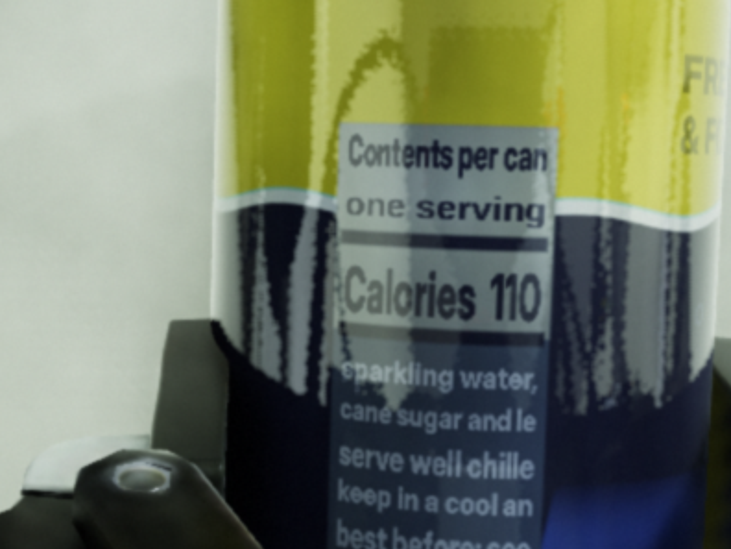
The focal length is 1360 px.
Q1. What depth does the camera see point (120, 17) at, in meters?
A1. 0.205

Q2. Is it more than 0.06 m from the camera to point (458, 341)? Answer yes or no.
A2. Yes.

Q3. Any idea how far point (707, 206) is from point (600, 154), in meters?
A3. 0.018

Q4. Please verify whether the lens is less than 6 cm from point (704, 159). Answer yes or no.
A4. No.

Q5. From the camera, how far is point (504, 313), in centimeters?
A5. 13.1

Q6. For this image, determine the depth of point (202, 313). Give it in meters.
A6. 0.212

